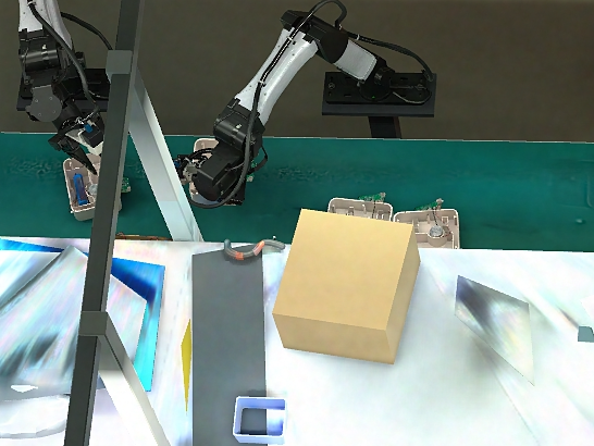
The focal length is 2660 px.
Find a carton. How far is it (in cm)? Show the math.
Location: (363, 273)
Endpoints: (335, 355), (357, 216)
Size in the image = sqrt((357 - 335)^2 + (355 - 216)^2) = 141 px
Physical size: about 24.2 cm
Distance from the camera = focal length * physical size / size in the image = 2660 * 24.2 / 141 = 456.5 cm
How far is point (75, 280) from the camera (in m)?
4.64
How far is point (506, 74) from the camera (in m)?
6.10
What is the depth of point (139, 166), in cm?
526.9
